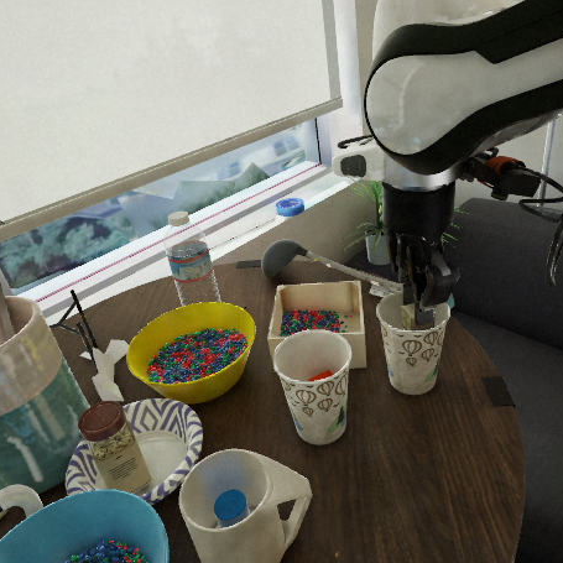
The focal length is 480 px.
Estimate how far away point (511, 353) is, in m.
1.559
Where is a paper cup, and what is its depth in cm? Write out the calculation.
Location: (324, 350)
Opposite edges: (311, 329), (311, 443)
Span in pixels = 443 − 329 = 114 px
Real span ≈ 13.3 cm
Depth = focal length × real span ÷ span in pixels = 480 × 13.3 ÷ 114 = 56.0 cm
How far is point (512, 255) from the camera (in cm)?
153.2
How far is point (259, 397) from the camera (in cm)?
64.1
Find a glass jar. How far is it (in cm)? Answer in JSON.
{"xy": [118, 455], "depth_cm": 49.5}
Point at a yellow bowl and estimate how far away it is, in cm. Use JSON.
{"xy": [187, 360], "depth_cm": 69.0}
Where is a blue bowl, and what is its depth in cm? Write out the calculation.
Location: (107, 521)
Opposite edges: (74, 493), (74, 554)
Span in pixels = 554 − 493 = 61 px
Real span ≈ 6.0 cm
Depth = focal length × real span ÷ span in pixels = 480 × 6.0 ÷ 61 = 47.2 cm
